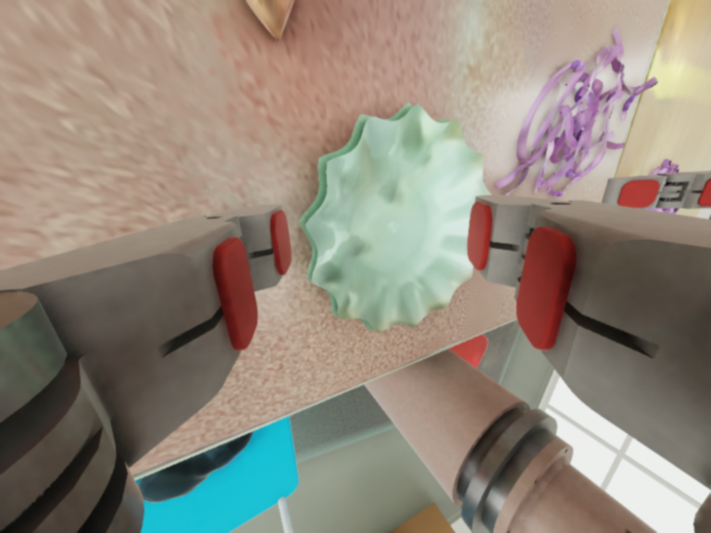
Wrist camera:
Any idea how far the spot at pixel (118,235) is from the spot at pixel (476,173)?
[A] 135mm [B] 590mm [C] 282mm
[C]
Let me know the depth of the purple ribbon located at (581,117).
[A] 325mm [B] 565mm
[A]
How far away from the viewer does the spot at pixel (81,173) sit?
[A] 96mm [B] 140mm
[B]
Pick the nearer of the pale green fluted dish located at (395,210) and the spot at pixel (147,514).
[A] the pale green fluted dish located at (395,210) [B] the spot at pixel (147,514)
[A]
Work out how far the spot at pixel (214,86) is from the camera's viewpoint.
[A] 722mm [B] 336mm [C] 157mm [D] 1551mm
[C]
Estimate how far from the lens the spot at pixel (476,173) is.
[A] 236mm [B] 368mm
[A]
